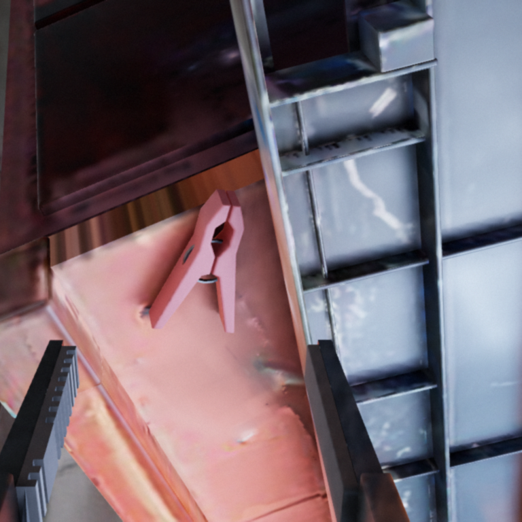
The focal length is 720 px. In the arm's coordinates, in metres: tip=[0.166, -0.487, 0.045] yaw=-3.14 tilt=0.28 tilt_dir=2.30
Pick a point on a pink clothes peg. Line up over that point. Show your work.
Pink clothes peg: at (211, 257)
Where the gripper would land: (160, 238)
Offset right in the picture: about 0.015 m
Offset up in the picture: about -0.002 m
Picture right, in the arm's axes = (cos(yaw), sin(yaw)) = (cos(-3.14), sin(-3.14)) = (-1.000, -0.002)
Picture up, in the arm's axes = (-sin(yaw), cos(yaw)) = (0.002, -1.000)
Move = offset right * picture right + offset up * picture up = 0.015 * (-1.000, -0.002) + (-0.002) * (0.002, -1.000) = (-0.015, 0.002) m
Target = tip + move = (0.166, -0.487) + (-0.015, 0.002) = (0.151, -0.485) m
Distance to move = sqrt((-0.015)^2 + 0.002^2) = 0.015 m
Lined up to begin with (within 0.02 m)? 0.015 < 0.02, so yes
